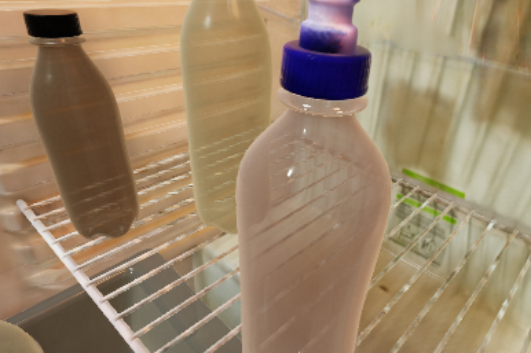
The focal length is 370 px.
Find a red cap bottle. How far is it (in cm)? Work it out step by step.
Location: (233, 73)
Edges: (184, 98), (272, 98)
Apparent size = 272 - 184 = 88 px
Actual size ≈ 6.3 cm
Depth = focal length × actual size / apparent size = 370 × 6.3 / 88 = 26.5 cm
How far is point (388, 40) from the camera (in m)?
0.431
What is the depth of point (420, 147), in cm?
45.5
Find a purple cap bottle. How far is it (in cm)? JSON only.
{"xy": [330, 161], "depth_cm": 11.3}
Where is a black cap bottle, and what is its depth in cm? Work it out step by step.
Location: (107, 194)
Edges: (50, 38), (117, 237)
Apparent size = √((117 - 50)² + (237 - 38)²) = 210 px
Actual size ≈ 15.1 cm
Depth = focal length × actual size / apparent size = 370 × 15.1 / 210 = 26.6 cm
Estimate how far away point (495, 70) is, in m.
0.371
